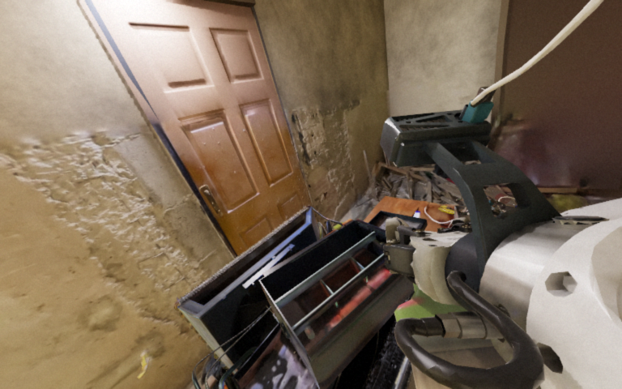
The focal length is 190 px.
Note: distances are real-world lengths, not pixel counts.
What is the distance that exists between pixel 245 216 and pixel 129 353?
0.923 metres

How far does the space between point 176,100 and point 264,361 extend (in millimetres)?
1246

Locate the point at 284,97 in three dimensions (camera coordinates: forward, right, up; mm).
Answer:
(1563, -215, 790)

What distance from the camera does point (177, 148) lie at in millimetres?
1061

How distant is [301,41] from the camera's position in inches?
63.71

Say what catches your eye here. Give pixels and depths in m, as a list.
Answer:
- dark open box (353, 274): 0.387 m
- brown door (248, 178): 1.415 m

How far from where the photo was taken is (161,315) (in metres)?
1.102

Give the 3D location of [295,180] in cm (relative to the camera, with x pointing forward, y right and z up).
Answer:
(176.8, -14.6, 13.1)

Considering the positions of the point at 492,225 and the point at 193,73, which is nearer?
the point at 492,225

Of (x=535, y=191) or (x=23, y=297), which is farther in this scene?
(x=23, y=297)

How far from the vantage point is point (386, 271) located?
1.234 feet

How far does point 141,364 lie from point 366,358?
4.367ft

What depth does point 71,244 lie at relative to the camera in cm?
82.3

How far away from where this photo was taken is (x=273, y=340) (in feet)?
1.071

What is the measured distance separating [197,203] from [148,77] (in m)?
0.681

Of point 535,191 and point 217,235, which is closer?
point 535,191

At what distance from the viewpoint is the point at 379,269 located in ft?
1.261

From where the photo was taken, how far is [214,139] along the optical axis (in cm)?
120.2
